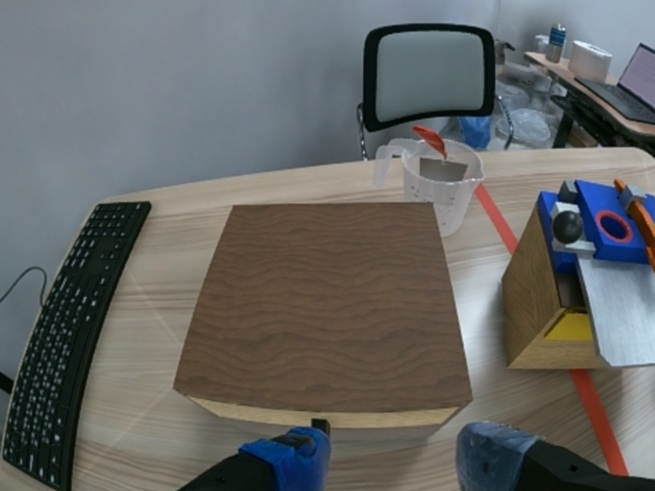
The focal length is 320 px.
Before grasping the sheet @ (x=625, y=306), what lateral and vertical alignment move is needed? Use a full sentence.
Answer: You point straight at the sheet after moving 156 millimetres right and 6 millimetres up.
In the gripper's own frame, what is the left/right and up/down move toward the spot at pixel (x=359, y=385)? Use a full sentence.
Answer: To center the spot at pixel (x=359, y=385) on the tool axis, the gripper moves 12 millimetres left and 17 millimetres down.
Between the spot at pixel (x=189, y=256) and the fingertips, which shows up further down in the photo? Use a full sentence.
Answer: In the photo, the fingertips appear further down.
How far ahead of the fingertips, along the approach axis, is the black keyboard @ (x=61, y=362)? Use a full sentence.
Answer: Only counting the approach direction, the black keyboard @ (x=61, y=362) is forward of the fingertip plane by 128 millimetres.
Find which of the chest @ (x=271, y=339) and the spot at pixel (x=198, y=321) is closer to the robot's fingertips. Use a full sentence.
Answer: Comparing distances from the fingertips to the chest @ (x=271, y=339) and to the spot at pixel (x=198, y=321), the shorter one belongs to the chest @ (x=271, y=339).
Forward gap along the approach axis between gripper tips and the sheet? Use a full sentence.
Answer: The remaining forward travel before the fingers are even with the sheet is 77 millimetres.
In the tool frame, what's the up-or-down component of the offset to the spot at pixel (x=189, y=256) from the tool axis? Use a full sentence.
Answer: In the tool frame, the up-or-down offset from the tool line to the spot at pixel (x=189, y=256) is 15 millimetres up.
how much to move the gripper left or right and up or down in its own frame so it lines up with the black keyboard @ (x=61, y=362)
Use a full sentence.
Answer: In the gripper's frame, pointing the fingers straight at the black keyboard @ (x=61, y=362) calls for a shift of 350 millimetres left and 98 millimetres down.
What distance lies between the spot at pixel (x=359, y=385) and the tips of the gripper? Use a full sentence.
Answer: The spot at pixel (x=359, y=385) sits 62 millimetres from the gripper's fingertips.
